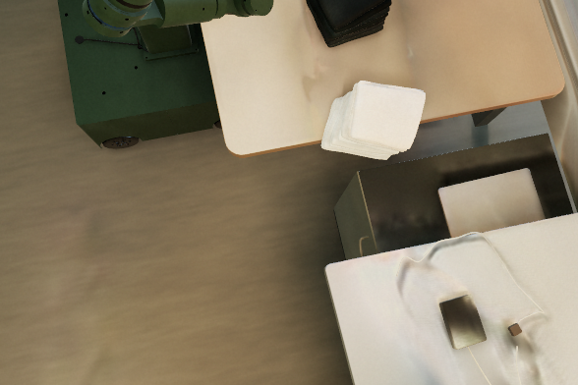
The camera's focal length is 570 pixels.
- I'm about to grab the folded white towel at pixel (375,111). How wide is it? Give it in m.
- around 0.16m
